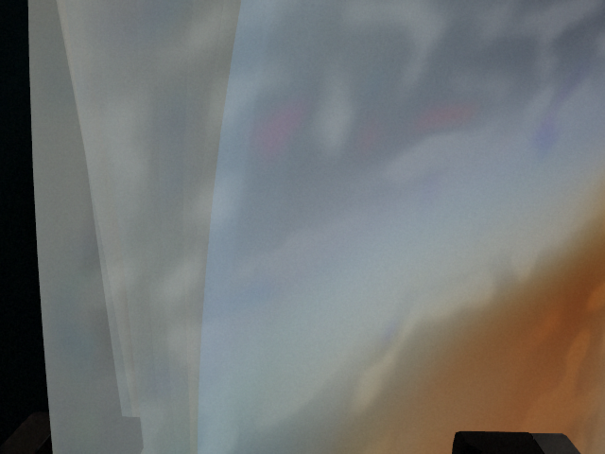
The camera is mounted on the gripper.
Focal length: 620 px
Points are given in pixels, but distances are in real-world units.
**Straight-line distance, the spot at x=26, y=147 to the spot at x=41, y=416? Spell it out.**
Thirty-nine millimetres

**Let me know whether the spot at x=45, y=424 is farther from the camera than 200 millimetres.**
No

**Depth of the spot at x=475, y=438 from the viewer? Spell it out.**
Eighty-two millimetres

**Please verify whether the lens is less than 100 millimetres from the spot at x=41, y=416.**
Yes

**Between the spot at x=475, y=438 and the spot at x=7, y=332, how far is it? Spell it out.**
Seventy-three millimetres

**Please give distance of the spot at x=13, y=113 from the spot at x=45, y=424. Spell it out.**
Forty-four millimetres

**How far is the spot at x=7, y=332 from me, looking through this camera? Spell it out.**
Ninety-nine millimetres

